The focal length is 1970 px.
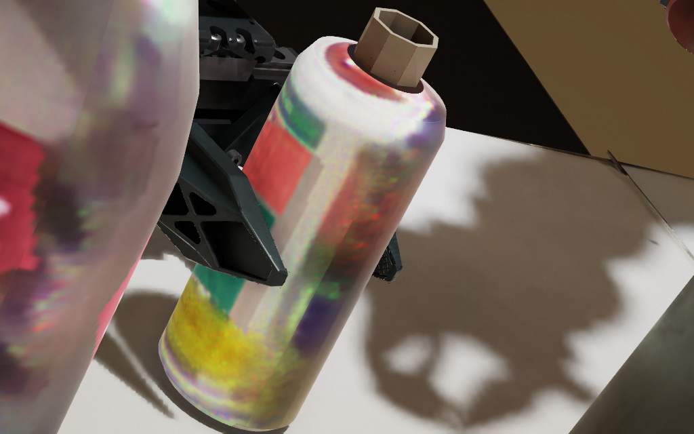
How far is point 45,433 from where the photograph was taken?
412 mm

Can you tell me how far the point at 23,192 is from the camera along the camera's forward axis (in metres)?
0.367

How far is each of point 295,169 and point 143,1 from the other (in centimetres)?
16.6

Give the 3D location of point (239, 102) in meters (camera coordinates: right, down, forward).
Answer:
(-0.033, -0.035, 0.596)

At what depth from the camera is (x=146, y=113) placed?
371mm

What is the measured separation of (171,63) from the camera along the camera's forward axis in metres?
0.374

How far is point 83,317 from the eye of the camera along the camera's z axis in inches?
15.43

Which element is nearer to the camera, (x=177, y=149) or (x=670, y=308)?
(x=177, y=149)

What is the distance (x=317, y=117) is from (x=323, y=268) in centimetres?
4.3

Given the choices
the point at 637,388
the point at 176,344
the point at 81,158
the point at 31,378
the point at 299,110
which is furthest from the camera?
the point at 176,344

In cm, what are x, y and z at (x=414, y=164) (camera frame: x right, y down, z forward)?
(1.8, -1.4, 52.7)

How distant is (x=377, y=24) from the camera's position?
52.2cm

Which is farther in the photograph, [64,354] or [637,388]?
[637,388]

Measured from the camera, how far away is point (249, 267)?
53.1 centimetres

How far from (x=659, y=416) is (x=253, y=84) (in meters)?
0.186

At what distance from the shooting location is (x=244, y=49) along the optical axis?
57.9 cm

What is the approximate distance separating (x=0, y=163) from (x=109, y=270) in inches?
1.41
